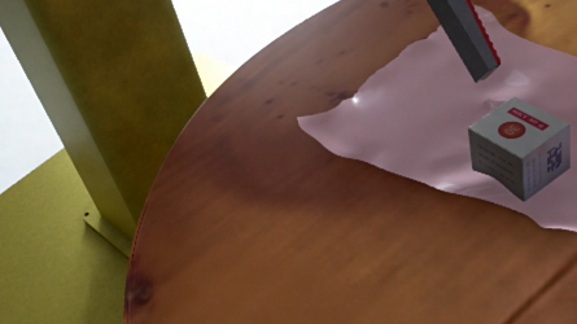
1. Exceeds 2.9 cm in width: the small white box?
Yep
2. How far is the small white box from where the picture was taken?
47.8 cm
